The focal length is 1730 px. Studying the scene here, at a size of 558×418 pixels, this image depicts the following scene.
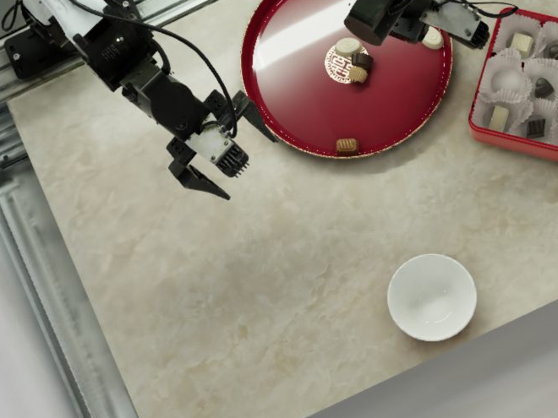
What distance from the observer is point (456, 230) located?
2.372m

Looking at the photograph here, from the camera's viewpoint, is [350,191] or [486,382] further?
[350,191]

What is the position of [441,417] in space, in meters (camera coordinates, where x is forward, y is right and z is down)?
(1.815, 0.169, 0.217)

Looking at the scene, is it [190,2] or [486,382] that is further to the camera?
[190,2]

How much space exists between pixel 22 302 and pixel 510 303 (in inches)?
26.58

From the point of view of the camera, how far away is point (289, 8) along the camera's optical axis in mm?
2484

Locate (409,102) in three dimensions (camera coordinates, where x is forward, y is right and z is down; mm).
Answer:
(2424, 183, -149)

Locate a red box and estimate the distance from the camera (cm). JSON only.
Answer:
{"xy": [547, 151], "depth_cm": 234.4}

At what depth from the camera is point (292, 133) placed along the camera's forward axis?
2.435 metres

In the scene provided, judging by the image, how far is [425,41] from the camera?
2434mm

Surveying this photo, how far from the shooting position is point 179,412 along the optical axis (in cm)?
236.0

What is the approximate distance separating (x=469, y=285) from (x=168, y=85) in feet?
1.655

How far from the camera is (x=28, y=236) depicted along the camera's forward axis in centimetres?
251.0

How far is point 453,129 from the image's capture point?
2409mm

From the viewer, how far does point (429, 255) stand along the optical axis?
2.309 m

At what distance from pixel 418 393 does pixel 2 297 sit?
0.839 metres

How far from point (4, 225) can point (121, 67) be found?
46.5 centimetres
